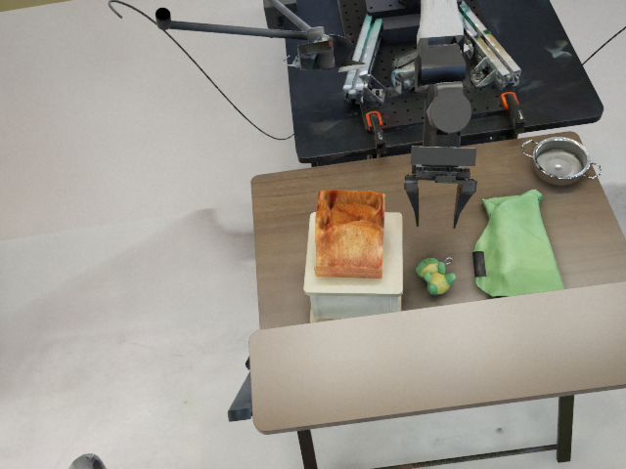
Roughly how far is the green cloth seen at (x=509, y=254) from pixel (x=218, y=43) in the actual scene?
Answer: 1.85 m
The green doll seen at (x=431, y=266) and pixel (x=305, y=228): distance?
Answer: 0.24 m
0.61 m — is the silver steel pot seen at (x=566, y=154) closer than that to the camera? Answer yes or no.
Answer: No
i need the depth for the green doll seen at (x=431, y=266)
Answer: 1.11 m
